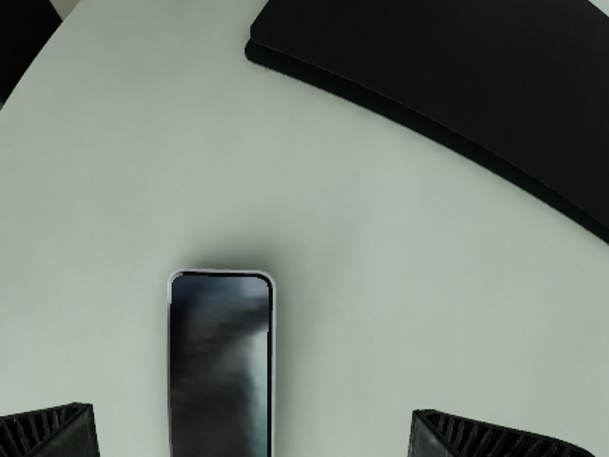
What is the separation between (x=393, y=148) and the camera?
0.18m

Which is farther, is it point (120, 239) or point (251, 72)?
point (251, 72)

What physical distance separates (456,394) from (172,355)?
144 mm

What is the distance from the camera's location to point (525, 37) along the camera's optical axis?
0.20m

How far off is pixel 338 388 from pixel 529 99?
8.12 inches

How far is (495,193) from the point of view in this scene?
187 mm

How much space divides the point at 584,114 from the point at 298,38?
21.1 cm

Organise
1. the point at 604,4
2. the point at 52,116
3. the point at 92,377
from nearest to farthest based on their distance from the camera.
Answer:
the point at 92,377 → the point at 52,116 → the point at 604,4

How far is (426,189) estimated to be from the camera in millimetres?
183

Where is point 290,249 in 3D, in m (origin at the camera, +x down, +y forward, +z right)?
(0.010, 0.170, -0.007)

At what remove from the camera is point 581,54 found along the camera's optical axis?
20.4cm

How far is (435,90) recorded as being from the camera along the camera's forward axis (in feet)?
0.59

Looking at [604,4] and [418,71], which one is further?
[604,4]

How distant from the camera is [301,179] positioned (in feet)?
0.58

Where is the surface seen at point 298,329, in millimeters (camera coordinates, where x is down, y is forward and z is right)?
(48, 164, -2)

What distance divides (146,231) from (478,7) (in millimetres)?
261

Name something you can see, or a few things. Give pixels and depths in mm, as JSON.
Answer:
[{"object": "black clipboard folder", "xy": [452, 42], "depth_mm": 189}]

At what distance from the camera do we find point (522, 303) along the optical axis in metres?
0.18
